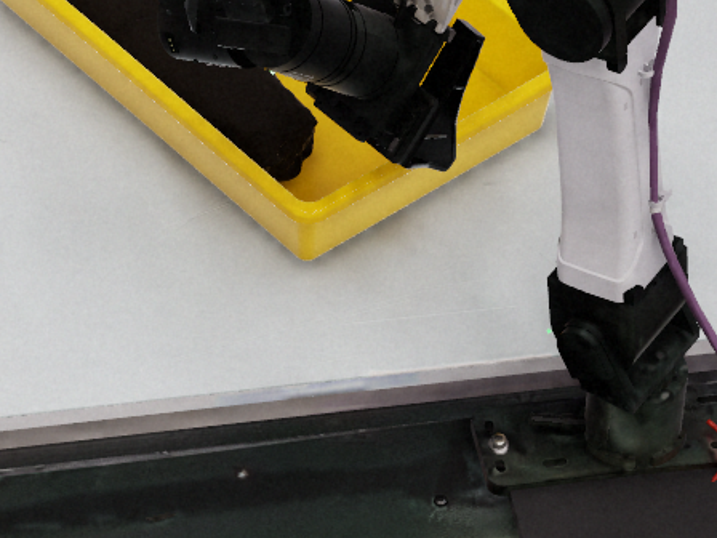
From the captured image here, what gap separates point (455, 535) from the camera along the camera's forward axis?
10.060 feet

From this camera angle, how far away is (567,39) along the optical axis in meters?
2.852

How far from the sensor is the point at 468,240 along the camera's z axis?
3253mm

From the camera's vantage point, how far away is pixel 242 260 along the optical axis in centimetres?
323.3

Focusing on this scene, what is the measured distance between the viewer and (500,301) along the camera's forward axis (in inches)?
126.54

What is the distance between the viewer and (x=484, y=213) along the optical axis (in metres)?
3.272

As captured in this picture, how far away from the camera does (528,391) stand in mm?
3200
